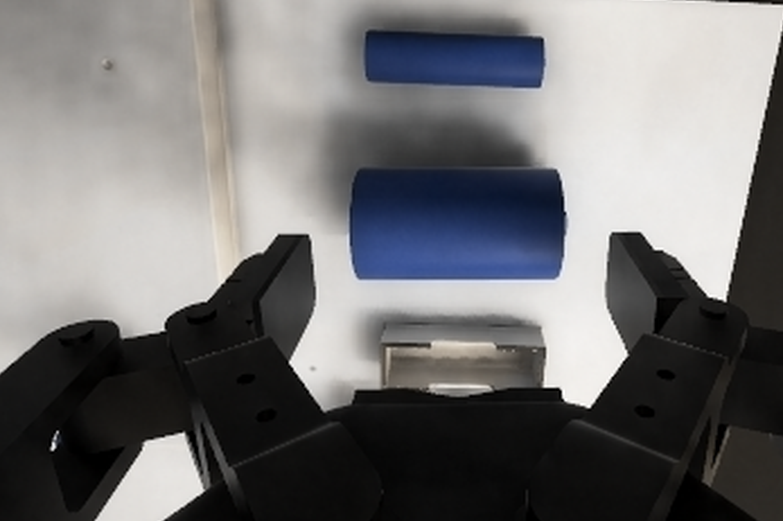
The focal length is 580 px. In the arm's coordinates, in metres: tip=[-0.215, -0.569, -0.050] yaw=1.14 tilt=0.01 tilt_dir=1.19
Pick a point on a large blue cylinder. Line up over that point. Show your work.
Large blue cylinder: pixel (456, 231)
Spot straight below the gripper: (461, 254)
Gap right in the picture ~ -0.001 m
Gap up in the picture ~ 0.007 m
Picture right, in the arm's axes = (cos(yaw), sin(yaw)) = (cos(1.14), sin(1.14)) = (0.418, 0.909)
Picture up, in the arm's axes = (-sin(yaw), cos(yaw)) = (-0.909, 0.418)
Move = gap right * picture right + gap up * picture up = -0.001 * (0.418, 0.909) + 0.007 * (-0.909, 0.418) = (-0.007, 0.002) m
Goal = tip + move = (-0.215, -0.569) + (-0.007, 0.002) = (-0.222, -0.567) m
Distance to move = sqrt((-0.007)**2 + 0.002**2) = 0.007 m
Already lined up (within 0.02 m)? 0.007 < 0.02, so yes
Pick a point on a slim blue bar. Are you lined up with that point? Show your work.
Slim blue bar: pixel (443, 53)
Spot straight below the gripper: (461, 254)
Gap right in the picture ~ -0.004 m
Gap up in the picture ~ 0.052 m
Picture right, in the arm's axes = (cos(yaw), sin(yaw)) = (cos(1.14), sin(1.14)) = (0.418, 0.909)
Picture up, in the arm's axes = (-sin(yaw), cos(yaw)) = (-0.909, 0.418)
Move = gap right * picture right + gap up * picture up = -0.004 * (0.418, 0.909) + 0.052 * (-0.909, 0.418) = (-0.049, 0.018) m
Goal = tip + move = (-0.215, -0.569) + (-0.049, 0.018) = (-0.264, -0.551) m
Distance to move = sqrt((-0.049)**2 + 0.018**2) = 0.052 m
Lined up (within 0.02 m)? 0.052 >= 0.02, so no
